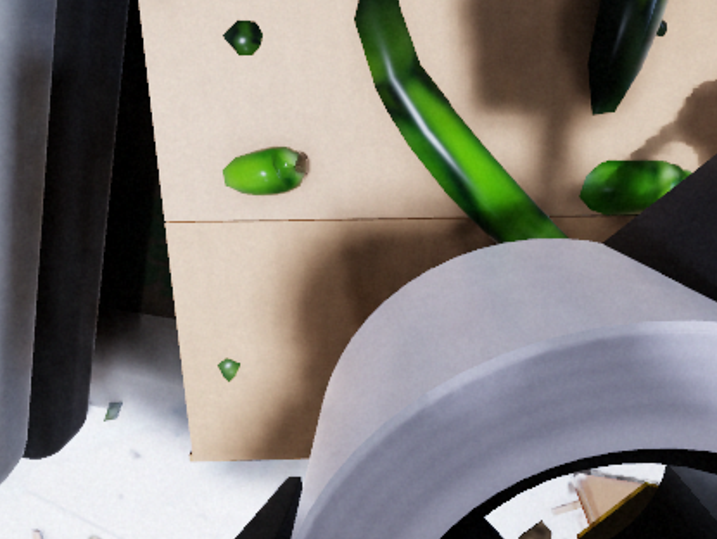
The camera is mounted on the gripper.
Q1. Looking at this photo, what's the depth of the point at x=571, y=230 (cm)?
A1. Its depth is about 14.9 cm.

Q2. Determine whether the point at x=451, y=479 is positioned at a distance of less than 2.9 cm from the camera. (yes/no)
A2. No

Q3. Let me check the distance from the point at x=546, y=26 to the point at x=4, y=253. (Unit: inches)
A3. Close to 13.2 in.

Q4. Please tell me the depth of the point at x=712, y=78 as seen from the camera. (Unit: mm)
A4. Estimated at 135 mm.

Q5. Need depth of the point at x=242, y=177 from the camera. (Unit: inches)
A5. Its depth is about 5.5 in.

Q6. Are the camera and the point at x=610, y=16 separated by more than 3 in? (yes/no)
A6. Yes

